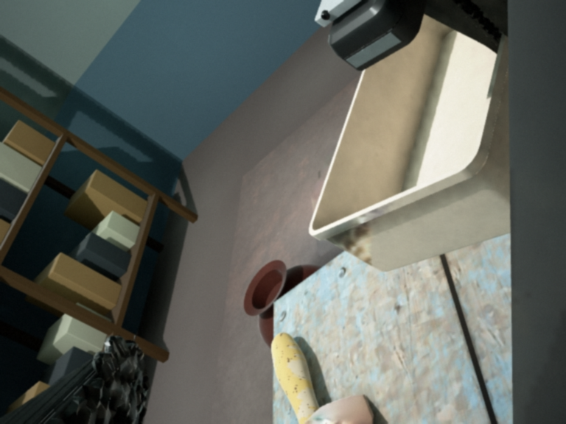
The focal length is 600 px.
Would you say the paint brush located at (285, 344) sits under 40 cm away from the camera? (yes/no) Answer: No.
Looking from the camera, how much further away is point (360, 273) than point (498, 130), in cm? Answer: About 29.2 cm.
how far past point (63, 410) is point (343, 365), depth-wise
Give it in cm. Answer: About 44.9 cm.
Quick one: depth of point (261, 380), in cm? Answer: About 184.3 cm.
Compute the depth of point (416, 406) in camera coordinates. Give it in cm. Answer: About 44.3 cm.
